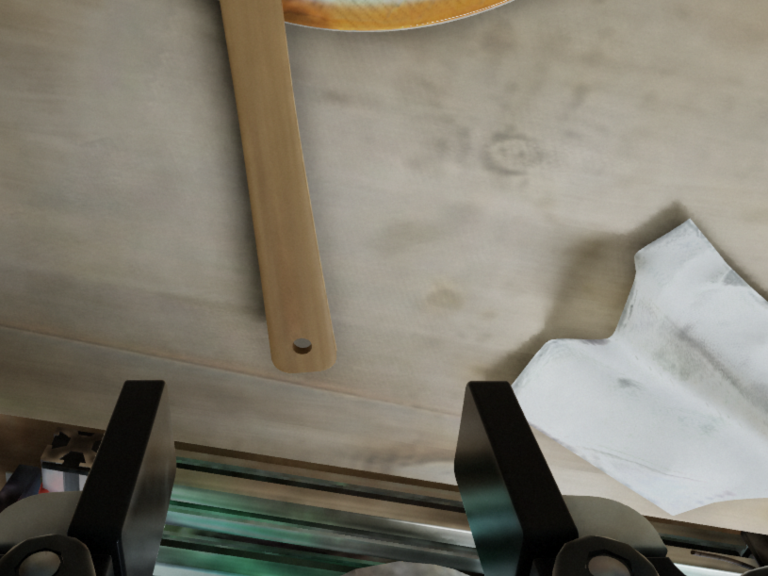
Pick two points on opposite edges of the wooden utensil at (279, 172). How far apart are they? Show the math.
Actual size ≈ 2.3 cm
Opposite edges: (247, 178), (305, 169)
Size in the image = √((305 − 247)² + (178 − 169)²) = 59 px
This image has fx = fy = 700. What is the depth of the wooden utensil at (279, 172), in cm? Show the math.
Distance = focal length × actual size ÷ size in the image = 700 × 2.3 ÷ 59 = 27.3 cm
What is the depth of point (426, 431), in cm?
36.9
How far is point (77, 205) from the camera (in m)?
0.310
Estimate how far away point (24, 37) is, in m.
0.273
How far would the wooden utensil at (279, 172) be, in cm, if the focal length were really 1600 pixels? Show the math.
Distance = focal length × actual size ÷ size in the image = 1600 × 2.3 ÷ 59 = 62.4 cm
